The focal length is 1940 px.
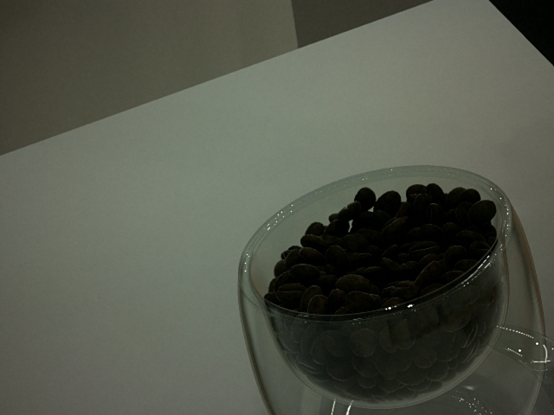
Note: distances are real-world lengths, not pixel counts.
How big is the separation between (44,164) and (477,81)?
0.653ft

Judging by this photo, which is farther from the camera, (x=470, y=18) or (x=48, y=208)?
(x=470, y=18)

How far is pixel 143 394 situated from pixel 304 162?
0.157 meters

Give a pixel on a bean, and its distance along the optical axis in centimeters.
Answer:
(355, 280), 60.0 centimeters

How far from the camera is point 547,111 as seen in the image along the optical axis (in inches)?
31.82

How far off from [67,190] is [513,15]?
0.343 metres

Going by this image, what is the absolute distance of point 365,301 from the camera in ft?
1.923

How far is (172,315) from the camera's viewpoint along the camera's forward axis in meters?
0.748

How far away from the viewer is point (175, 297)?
758mm

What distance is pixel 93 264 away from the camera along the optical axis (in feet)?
2.608

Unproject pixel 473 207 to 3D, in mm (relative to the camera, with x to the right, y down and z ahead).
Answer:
(61, 0, 608)

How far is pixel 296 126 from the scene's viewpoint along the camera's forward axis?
85.1cm

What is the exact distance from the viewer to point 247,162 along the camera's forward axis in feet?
2.741

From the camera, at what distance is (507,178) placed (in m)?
0.771

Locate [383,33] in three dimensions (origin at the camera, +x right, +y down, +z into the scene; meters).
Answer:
(0.050, -0.082, 0.908)

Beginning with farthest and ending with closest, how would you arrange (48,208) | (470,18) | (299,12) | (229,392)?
(299,12) > (470,18) > (48,208) > (229,392)

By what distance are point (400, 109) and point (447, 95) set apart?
0.069 ft

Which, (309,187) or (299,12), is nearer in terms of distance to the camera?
(309,187)
